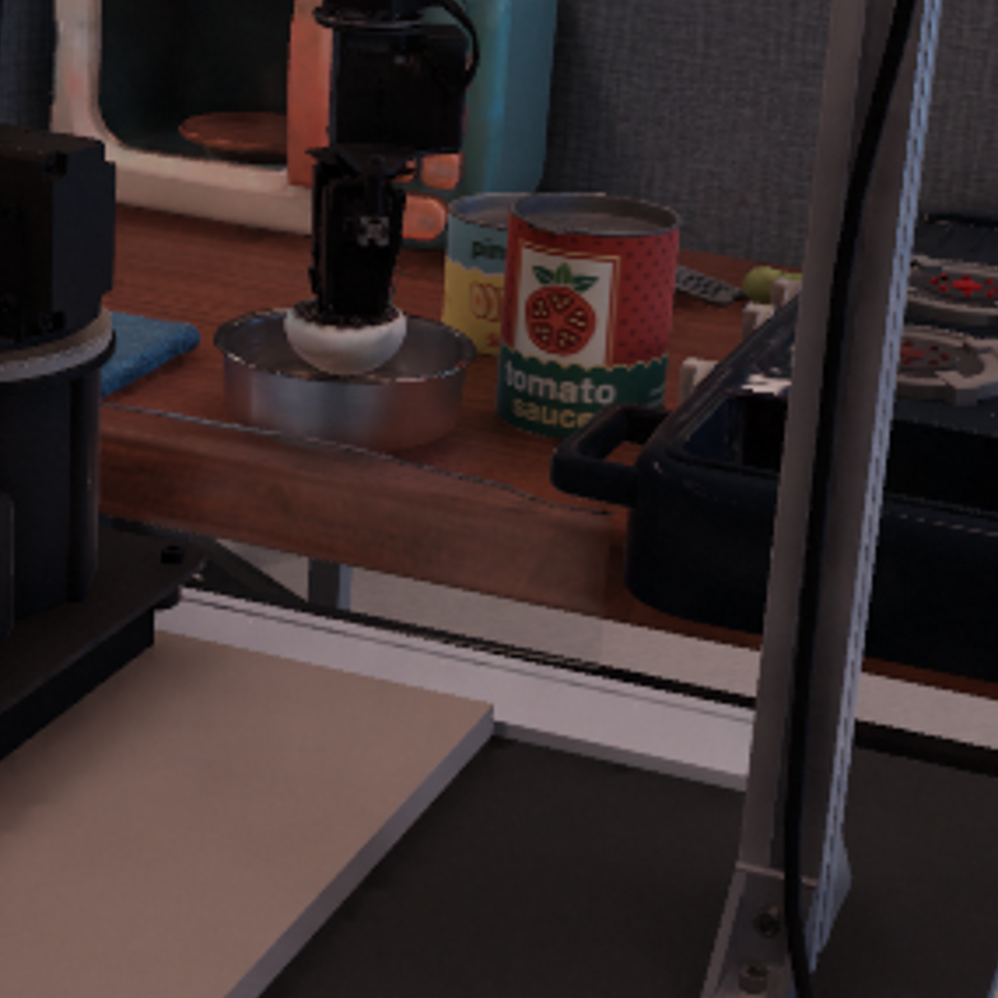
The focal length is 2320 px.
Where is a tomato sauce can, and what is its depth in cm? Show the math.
Location: (569, 337)
Opposite edges: (501, 311), (671, 323)
Apparent span = sqrt((671 - 501)**2 + (323 - 311)**2) = 170 px
Physical span ~ 6.4 cm
Distance = focal length * physical span / apparent span = 2320 * 6.4 / 170 = 87.3 cm
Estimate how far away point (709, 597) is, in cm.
71.1
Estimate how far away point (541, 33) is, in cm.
114.1
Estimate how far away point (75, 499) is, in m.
0.61
